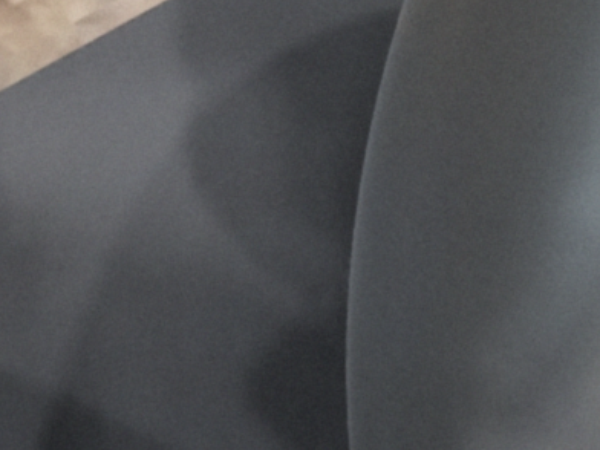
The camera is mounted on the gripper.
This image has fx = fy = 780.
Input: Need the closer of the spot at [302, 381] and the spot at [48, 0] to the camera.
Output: The spot at [302, 381].
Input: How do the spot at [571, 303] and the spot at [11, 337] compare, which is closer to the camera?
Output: The spot at [571, 303].
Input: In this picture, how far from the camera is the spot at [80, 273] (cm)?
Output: 16.6 cm.
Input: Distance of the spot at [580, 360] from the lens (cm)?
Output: 9.4 cm.
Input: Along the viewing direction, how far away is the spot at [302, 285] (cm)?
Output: 18.2 cm.
